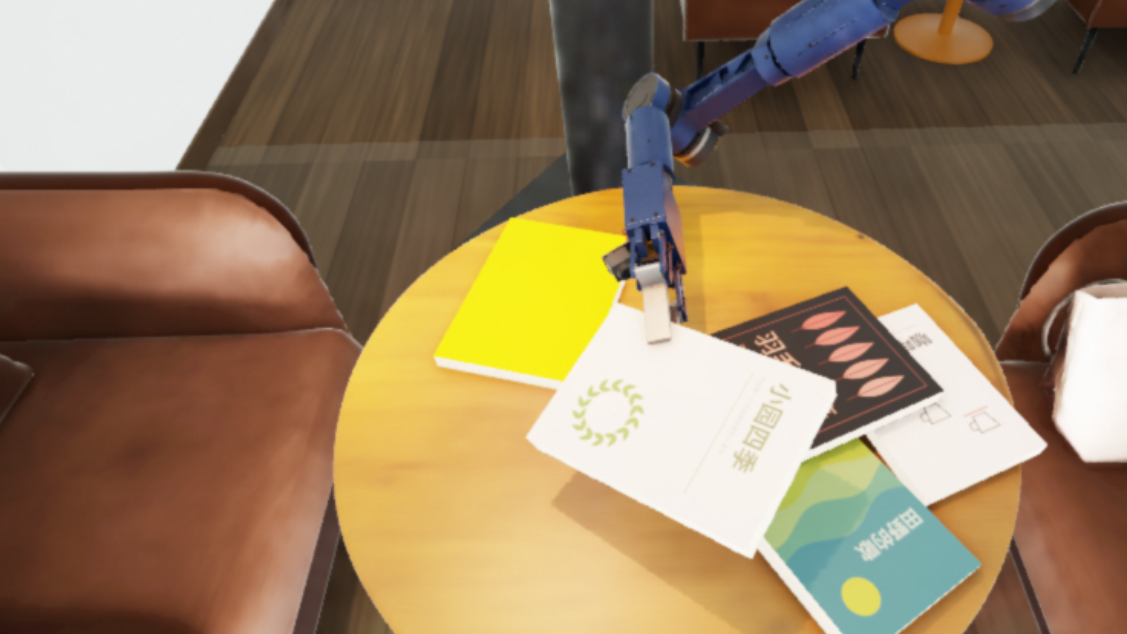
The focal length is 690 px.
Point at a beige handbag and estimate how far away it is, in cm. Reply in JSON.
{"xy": [1104, 386], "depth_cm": 103.1}
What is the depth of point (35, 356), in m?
1.157
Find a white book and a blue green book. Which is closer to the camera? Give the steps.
White book: pixel (708, 401), depth ≈ 56.1 cm
Blue green book: pixel (827, 515), depth ≈ 62.3 cm
Compare the depths: 56.1 < 62.3
Closer to the camera: white book
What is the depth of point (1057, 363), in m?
1.097
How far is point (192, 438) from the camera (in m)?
1.065
